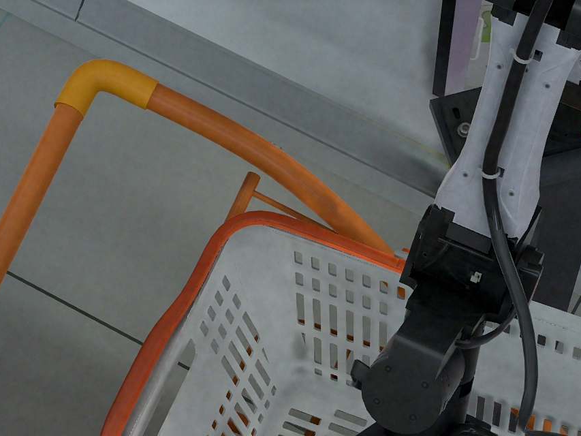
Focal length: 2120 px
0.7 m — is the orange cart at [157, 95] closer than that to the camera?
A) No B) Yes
A
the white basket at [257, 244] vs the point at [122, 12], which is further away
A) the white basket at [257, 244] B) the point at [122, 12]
B
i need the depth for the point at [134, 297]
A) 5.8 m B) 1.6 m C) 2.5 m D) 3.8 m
C
